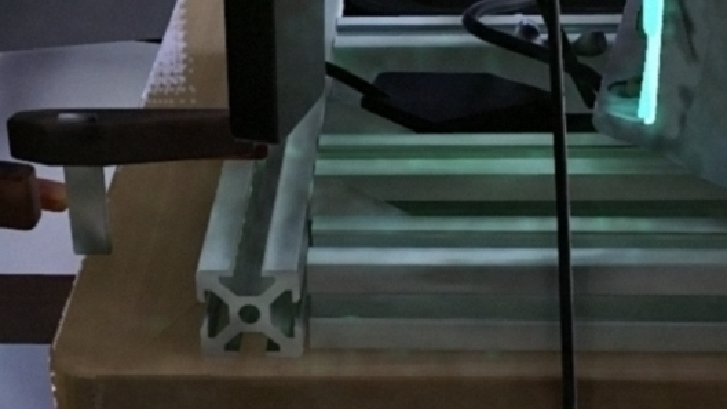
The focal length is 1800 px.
Q: How far back from the lens is point (463, 402)?
A: 3.196 m B: 1.459 m C: 0.304 m D: 0.666 m
A: D
Q: Depth to point (187, 57), please.
A: 0.924 m B: 1.930 m
A: A
Q: How far is point (658, 139) located from point (463, 402)?
A: 0.128 m B: 0.180 m
A: A
Q: Which has the lower depth value, point (481, 75) or point (708, 142)?
A: point (481, 75) B: point (708, 142)
A: B
